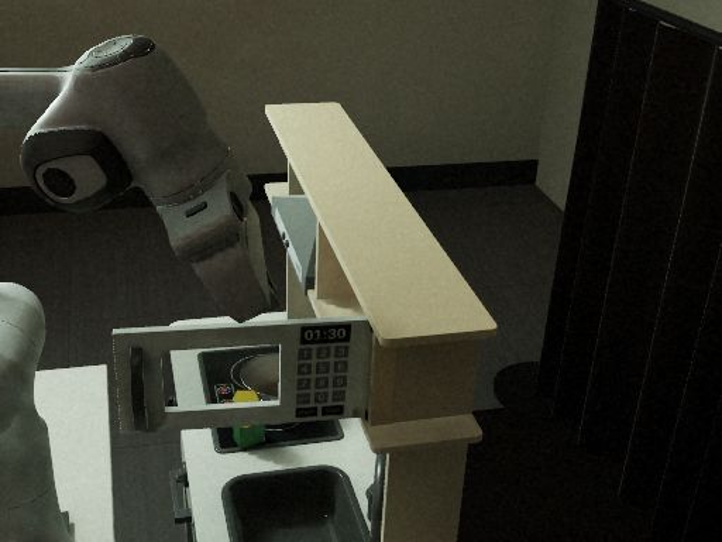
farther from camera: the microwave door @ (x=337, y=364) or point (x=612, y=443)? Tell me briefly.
Looks like point (x=612, y=443).

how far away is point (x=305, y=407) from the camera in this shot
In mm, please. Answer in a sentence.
Its depth is about 1050 mm.

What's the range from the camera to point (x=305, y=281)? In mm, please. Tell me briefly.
Roughly 1315 mm.

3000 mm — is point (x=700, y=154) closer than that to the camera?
Yep.

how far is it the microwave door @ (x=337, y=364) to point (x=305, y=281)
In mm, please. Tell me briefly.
~299 mm

